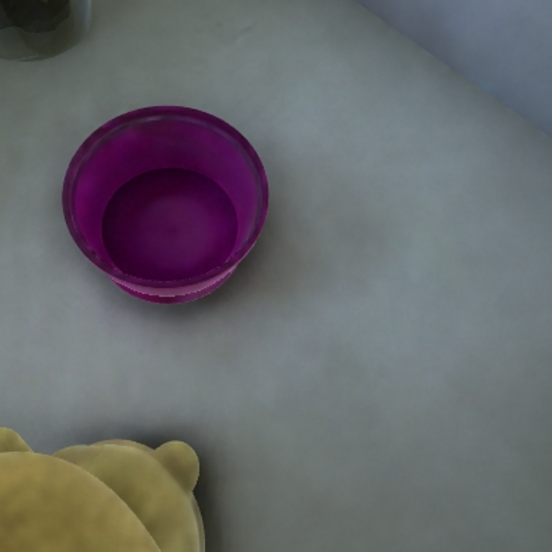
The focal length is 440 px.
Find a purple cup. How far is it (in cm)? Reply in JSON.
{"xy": [168, 214], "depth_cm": 15.8}
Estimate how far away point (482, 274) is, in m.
0.164
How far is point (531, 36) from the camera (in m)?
0.176
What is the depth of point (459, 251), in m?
0.168
